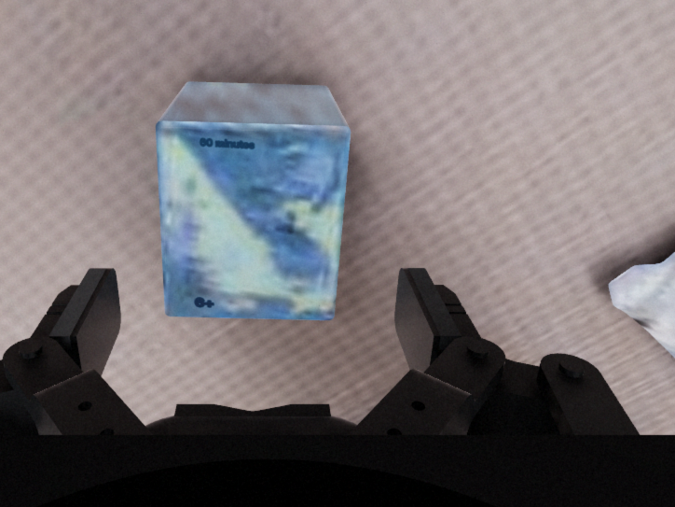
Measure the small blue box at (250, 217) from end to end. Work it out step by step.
Actual size ≈ 10.5 cm
Edge pixels: (248, 318), (254, 83)
Size in pixels = √((254 - 248)² + (318 - 83)²) = 235 px
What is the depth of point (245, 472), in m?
0.018
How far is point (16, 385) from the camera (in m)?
0.120
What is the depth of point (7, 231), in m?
0.306
